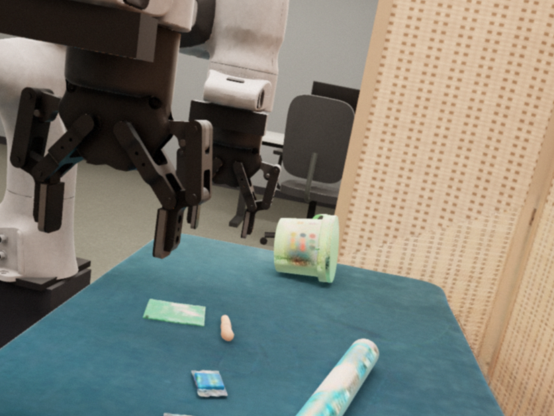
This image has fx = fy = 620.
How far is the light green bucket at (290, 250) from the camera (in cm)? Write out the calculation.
Actual size ~ 12.2 cm
Edge pixels: (299, 274), (304, 218)
Apparent size = sqrt((304 - 299)**2 + (274 - 218)**2) = 56 px
Distance from the camera = focal length * actual size / apparent size = 620 * 12.2 / 56 = 135.1 cm
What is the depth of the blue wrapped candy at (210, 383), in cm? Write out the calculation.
Actual size ~ 3.7 cm
Edge pixels: (195, 383), (223, 383)
Apparent size = 223 - 195 = 28 px
Distance from the camera = focal length * actual size / apparent size = 620 * 3.7 / 28 = 81.9 cm
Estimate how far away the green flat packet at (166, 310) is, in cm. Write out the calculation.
Actual size ~ 9.8 cm
Edge pixels: (145, 308), (204, 316)
Apparent size = sqrt((204 - 145)**2 + (316 - 308)**2) = 60 px
Distance from the camera = focal length * actual size / apparent size = 620 * 9.8 / 60 = 101.3 cm
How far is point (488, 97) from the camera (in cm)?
145.6
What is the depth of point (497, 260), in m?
1.548
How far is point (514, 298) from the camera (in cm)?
153.2
